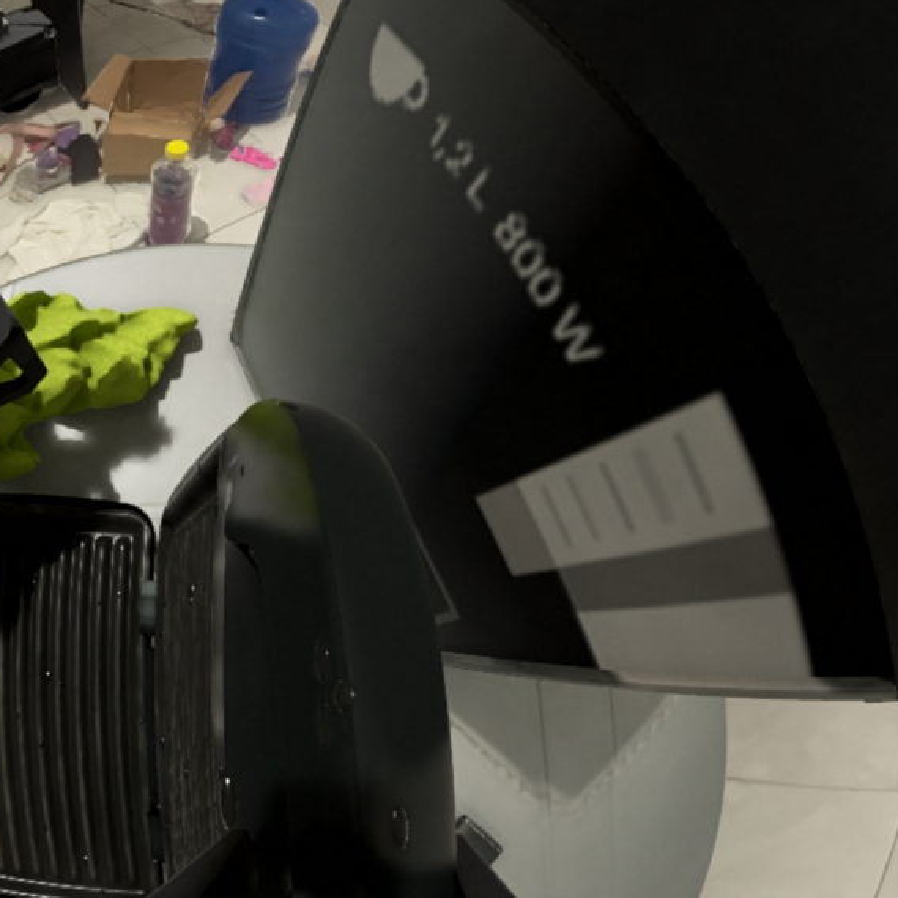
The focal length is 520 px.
closer_to_gripper pixel x=536, y=76 vs the black sandwich grill at x=40, y=734: pixel x=536, y=76
required lateral move for pixel x=84, y=810: left
pixel x=443, y=517 left/right from fingers: right 0.03 m
pixel x=443, y=517 approach depth from fingertips: 0.12 m
sensor-to-pixel x=84, y=810 distance: 0.19 m
